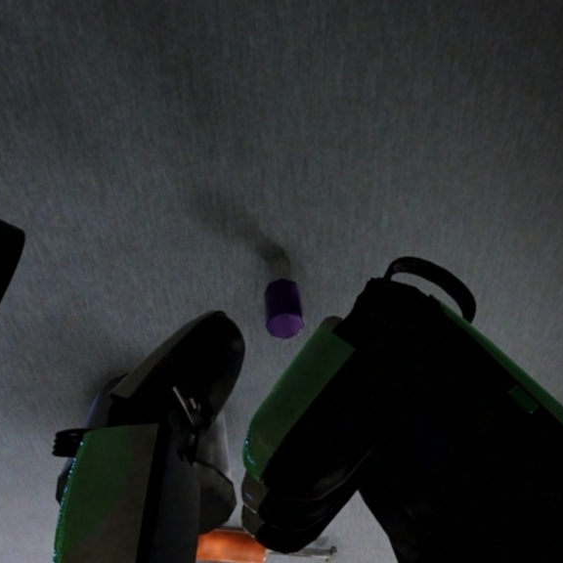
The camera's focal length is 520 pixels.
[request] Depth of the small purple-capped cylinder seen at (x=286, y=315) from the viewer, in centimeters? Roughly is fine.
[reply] Depth: 21 centimeters.
